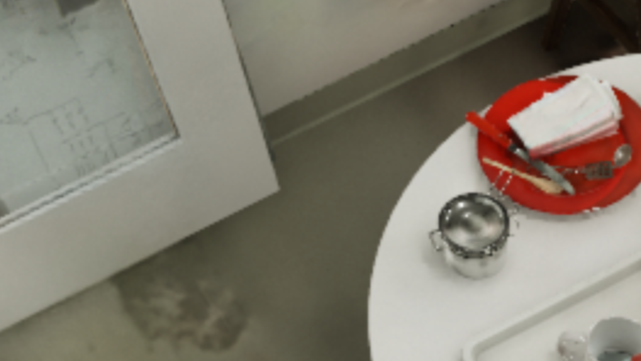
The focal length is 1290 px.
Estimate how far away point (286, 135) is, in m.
3.03
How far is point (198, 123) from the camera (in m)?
2.65
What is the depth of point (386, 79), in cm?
302.1
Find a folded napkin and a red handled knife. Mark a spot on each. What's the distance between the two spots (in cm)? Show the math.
Folded napkin: at (539, 128), depth ≈ 195.5 cm
Red handled knife: at (508, 145), depth ≈ 196.7 cm
Offset in the image plane ≈ 5.1 cm
Depth offset = 196.7 - 195.5 = 1.2 cm
Straight-line distance = √(offset in the image plane² + depth offset²) = √(5.1² + 1.2²) = 5.2 cm
